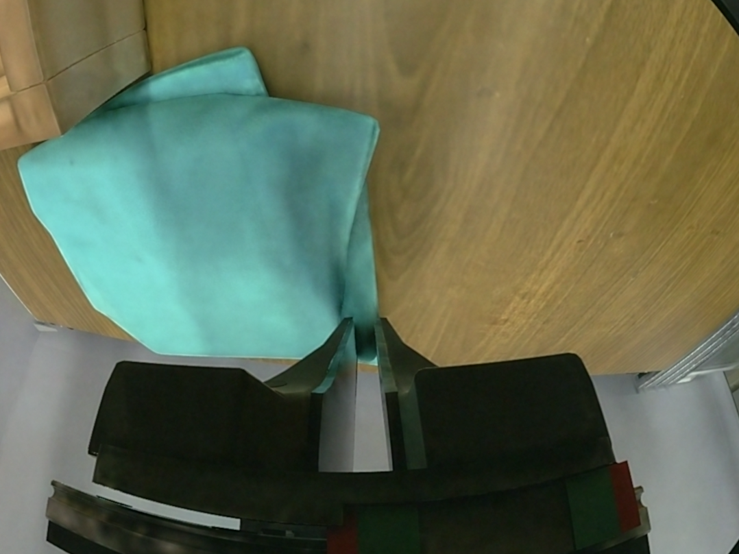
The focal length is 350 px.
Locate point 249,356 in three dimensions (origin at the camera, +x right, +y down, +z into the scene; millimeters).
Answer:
(-86, 57, 237)

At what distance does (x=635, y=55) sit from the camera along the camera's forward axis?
85 mm

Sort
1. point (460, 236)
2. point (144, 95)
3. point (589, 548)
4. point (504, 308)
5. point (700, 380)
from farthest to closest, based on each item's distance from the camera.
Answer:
point (700, 380), point (504, 308), point (460, 236), point (144, 95), point (589, 548)

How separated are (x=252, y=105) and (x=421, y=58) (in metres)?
0.06

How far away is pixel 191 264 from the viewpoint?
6.30 inches

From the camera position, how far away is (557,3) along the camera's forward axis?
0.08 metres

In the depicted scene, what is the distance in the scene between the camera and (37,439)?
0.671 ft

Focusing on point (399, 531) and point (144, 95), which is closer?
point (399, 531)

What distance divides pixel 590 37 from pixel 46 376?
0.49 m

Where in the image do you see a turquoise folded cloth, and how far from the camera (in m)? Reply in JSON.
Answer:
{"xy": [167, 188], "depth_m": 0.126}

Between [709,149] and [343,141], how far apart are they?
0.18m

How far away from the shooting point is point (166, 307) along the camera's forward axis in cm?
19.0

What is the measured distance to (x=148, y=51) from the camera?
0.288 ft

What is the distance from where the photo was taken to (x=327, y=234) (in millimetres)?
129

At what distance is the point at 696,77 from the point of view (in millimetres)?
83

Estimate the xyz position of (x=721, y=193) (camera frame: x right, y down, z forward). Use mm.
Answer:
(202, -49, 123)

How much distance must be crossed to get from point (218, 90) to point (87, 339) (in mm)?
339
